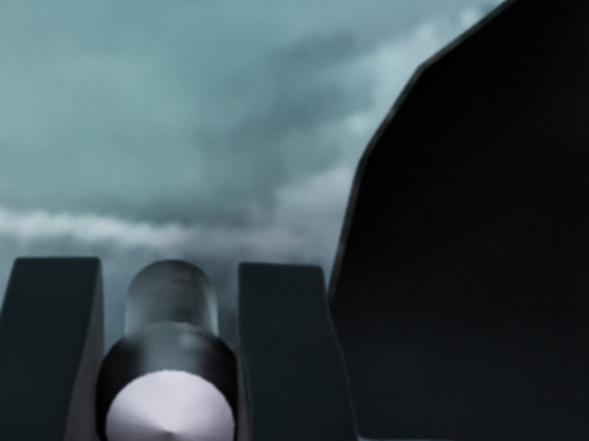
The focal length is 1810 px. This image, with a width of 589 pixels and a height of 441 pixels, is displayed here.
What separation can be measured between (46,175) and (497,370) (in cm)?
5.7

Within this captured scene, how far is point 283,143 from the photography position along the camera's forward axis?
0.15m

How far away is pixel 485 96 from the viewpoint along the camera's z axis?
17.6cm

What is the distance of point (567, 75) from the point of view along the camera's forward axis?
0.577 feet

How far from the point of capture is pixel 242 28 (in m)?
0.15

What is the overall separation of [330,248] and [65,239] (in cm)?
2.3

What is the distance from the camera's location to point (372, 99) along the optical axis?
0.502ft

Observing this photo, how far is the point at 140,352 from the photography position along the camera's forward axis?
0.14m

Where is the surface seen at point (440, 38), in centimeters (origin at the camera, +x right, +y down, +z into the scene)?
(1.2, -1.5, 15.1)

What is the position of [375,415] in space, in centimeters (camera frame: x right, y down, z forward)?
(0.8, 2.0, 18.8)

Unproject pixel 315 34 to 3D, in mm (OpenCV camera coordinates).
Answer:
(2, -15, 151)

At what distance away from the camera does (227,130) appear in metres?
0.15

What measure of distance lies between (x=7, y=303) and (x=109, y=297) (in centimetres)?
2.6

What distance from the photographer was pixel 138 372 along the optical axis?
136 mm

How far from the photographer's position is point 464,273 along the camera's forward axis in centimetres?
18.3

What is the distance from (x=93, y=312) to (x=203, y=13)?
0.03 meters
